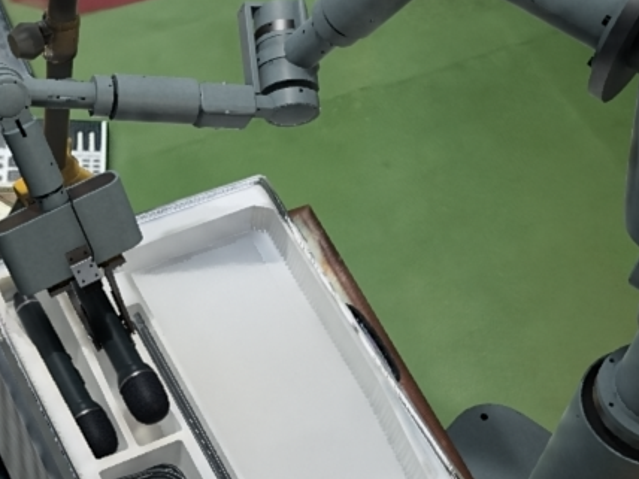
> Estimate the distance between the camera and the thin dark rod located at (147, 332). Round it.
The thin dark rod located at (147, 332) sits 1.9 m from the camera.
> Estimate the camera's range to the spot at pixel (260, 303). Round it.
The picture puts the spot at pixel (260, 303) at a depth of 2.0 m.
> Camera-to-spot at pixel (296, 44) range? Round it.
The spot at pixel (296, 44) appears at a camera distance of 1.9 m.
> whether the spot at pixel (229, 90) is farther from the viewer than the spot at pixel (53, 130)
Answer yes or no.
No
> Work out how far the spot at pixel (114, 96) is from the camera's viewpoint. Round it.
The camera is separated from the spot at pixel (114, 96) by 1.8 m.
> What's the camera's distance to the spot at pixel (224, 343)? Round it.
The depth at the spot at pixel (224, 343) is 2.0 m.
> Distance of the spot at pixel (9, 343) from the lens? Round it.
The spot at pixel (9, 343) lies at roughly 1.9 m from the camera.
